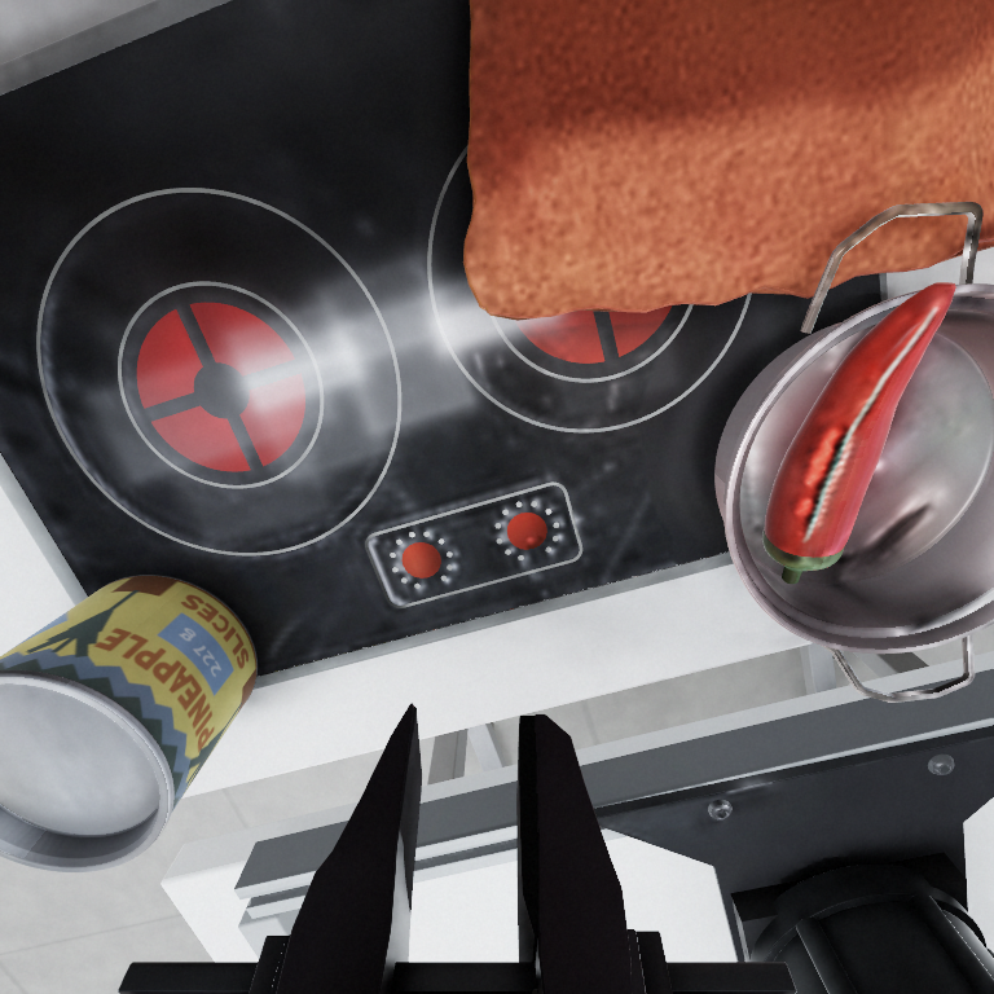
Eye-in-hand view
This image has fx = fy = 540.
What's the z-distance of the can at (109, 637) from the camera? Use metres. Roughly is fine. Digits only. 0.15
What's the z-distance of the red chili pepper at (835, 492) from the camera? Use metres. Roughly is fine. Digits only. 0.14
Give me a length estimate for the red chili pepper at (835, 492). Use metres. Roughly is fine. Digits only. 0.08
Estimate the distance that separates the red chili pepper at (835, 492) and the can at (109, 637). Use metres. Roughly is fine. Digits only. 0.20
